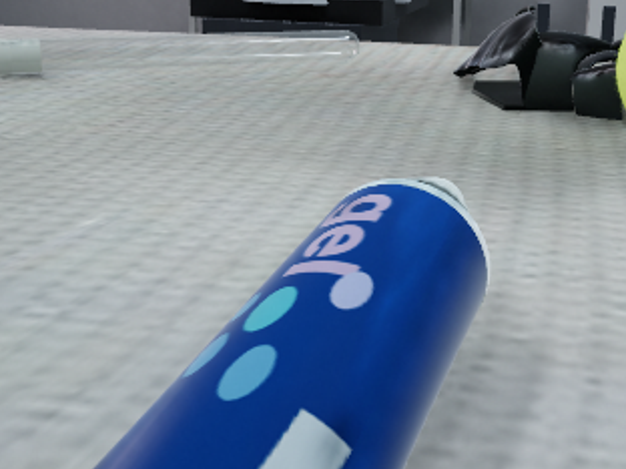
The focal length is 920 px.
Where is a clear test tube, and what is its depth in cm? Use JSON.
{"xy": [71, 61], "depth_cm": 48.5}
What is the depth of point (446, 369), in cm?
14.9
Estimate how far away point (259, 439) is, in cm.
10.8
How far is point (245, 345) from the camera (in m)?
0.125
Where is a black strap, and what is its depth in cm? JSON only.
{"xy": [558, 71], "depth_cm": 40.4}
